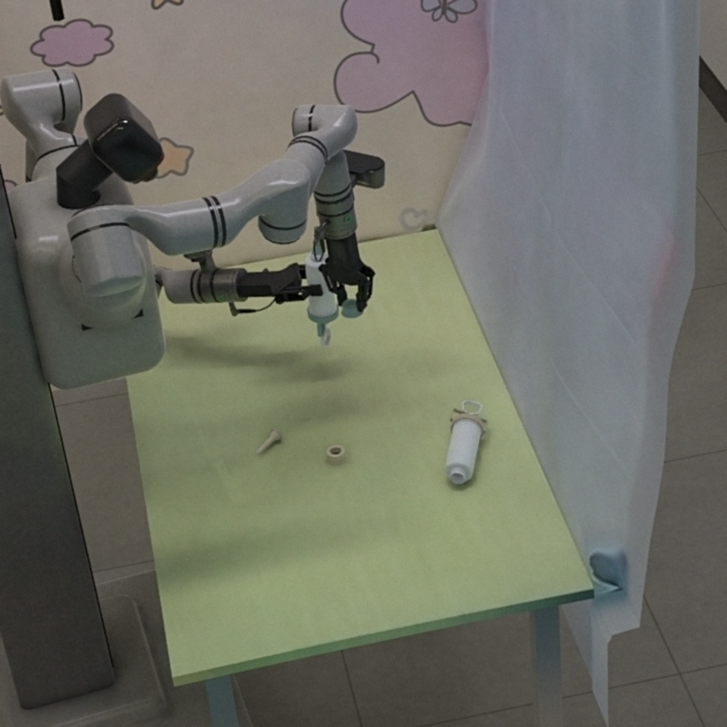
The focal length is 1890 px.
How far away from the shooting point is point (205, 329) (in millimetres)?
3252

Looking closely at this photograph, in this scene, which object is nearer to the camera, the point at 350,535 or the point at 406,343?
the point at 350,535

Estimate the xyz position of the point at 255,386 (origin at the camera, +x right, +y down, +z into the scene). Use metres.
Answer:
(-0.178, 0.038, 3.106)

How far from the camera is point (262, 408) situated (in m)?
3.06

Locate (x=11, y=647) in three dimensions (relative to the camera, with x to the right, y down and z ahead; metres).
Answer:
(-0.562, 0.454, 3.014)

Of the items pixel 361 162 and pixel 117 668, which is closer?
pixel 361 162

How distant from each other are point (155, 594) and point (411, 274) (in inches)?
28.61

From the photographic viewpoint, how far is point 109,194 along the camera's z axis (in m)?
2.70

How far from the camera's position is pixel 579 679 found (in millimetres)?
3524

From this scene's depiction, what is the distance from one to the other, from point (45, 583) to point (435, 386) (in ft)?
2.28

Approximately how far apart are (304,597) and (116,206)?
625 millimetres

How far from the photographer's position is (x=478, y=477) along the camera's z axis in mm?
2867

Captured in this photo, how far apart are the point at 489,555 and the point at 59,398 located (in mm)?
1900

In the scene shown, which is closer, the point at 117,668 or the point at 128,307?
the point at 128,307

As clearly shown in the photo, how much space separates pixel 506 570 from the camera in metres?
2.69

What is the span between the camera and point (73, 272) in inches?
101.65

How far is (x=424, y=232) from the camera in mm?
3445

